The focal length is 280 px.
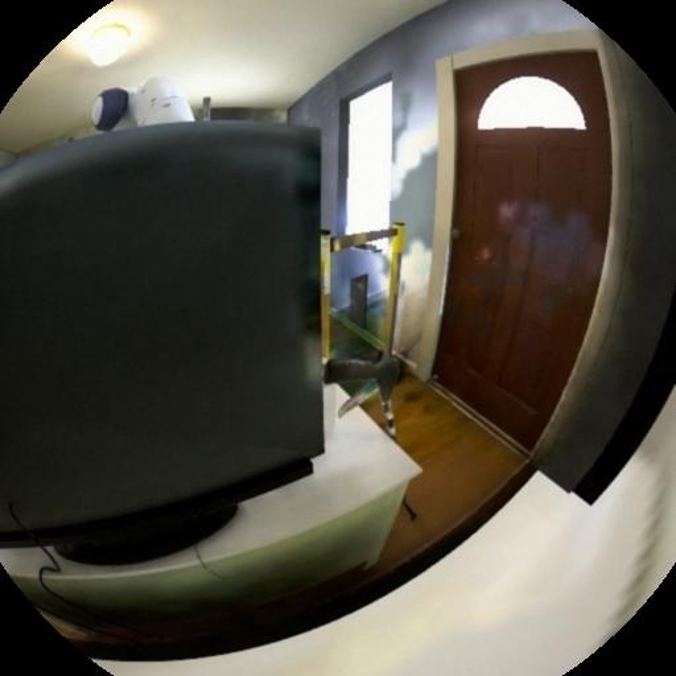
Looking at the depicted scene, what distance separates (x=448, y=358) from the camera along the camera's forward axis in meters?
1.66

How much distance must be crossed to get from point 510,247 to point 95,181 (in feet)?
4.79

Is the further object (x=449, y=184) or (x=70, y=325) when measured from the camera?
(x=449, y=184)

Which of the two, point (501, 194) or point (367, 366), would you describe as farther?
point (501, 194)

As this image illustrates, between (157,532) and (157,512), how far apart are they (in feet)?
0.16

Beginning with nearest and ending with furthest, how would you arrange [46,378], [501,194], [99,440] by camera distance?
[46,378]
[99,440]
[501,194]

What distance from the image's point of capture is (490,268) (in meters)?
1.26

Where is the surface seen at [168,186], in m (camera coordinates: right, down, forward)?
(-0.158, -0.140, 0.200)

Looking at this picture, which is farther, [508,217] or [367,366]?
[508,217]

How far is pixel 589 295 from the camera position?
816 millimetres

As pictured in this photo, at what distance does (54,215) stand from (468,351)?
171.3 centimetres

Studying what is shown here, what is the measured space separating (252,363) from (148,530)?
1.135 feet

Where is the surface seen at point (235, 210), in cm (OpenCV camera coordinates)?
(-9.7, -12.1, 23.5)

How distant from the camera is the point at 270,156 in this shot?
0.25 metres

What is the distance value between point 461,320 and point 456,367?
30.1cm

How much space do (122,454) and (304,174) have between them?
39.0cm

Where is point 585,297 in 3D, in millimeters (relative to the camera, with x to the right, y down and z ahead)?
(1033, -168, 836)

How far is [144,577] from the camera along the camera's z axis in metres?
0.28

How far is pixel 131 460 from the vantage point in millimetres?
244

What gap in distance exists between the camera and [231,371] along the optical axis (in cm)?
28.5

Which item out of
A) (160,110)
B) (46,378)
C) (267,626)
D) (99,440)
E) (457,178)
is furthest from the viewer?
(457,178)

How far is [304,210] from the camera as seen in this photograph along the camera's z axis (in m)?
0.30

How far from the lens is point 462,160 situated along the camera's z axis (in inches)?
47.48
